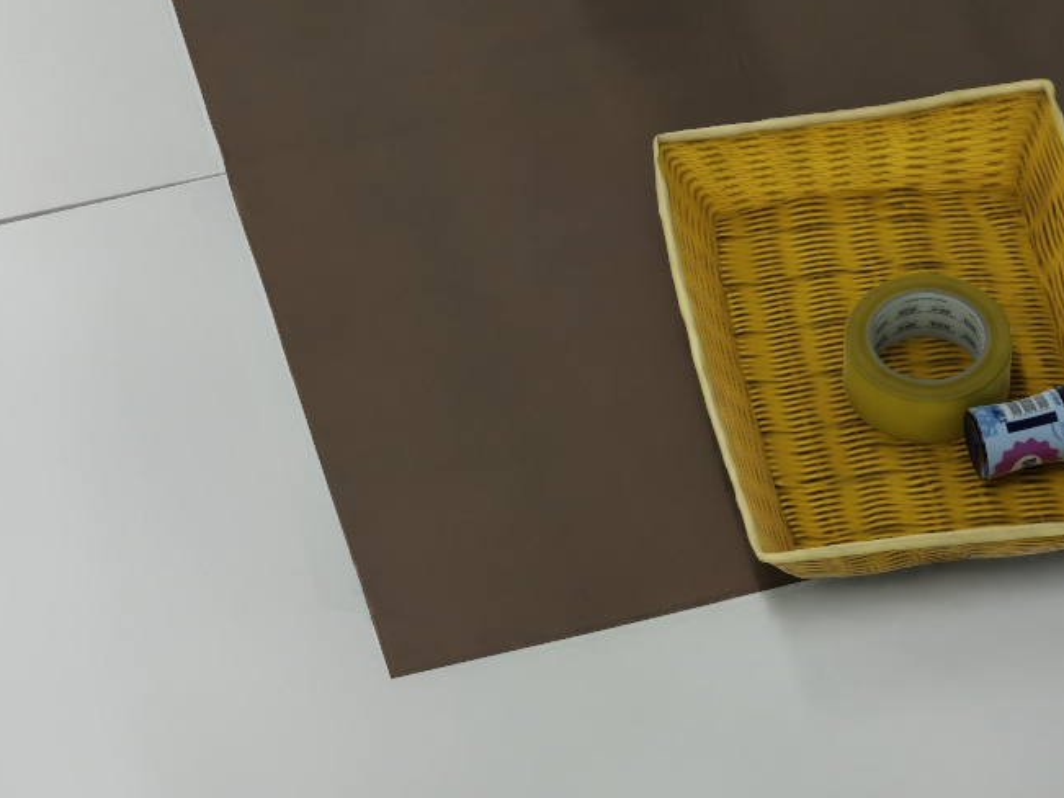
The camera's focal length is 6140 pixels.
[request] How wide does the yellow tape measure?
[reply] 11 centimeters
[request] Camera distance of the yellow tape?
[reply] 410 centimeters
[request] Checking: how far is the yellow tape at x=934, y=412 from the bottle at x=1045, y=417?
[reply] 7 centimeters
